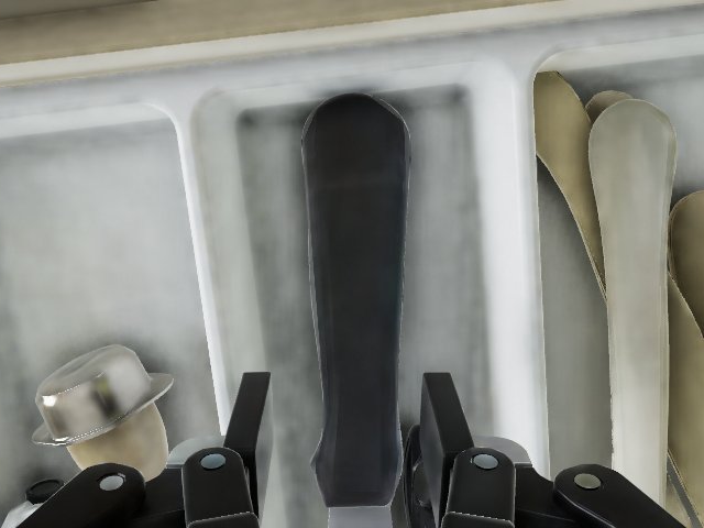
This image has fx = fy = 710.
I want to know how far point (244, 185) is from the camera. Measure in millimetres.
About 237 millimetres.
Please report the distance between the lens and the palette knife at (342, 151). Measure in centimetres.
About 22.0 centimetres.
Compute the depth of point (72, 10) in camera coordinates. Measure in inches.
About 5.9 inches.
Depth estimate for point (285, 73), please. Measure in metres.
About 0.191 metres.
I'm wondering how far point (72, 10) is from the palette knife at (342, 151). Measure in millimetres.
About 92 millimetres.
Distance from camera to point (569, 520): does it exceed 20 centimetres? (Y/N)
N.
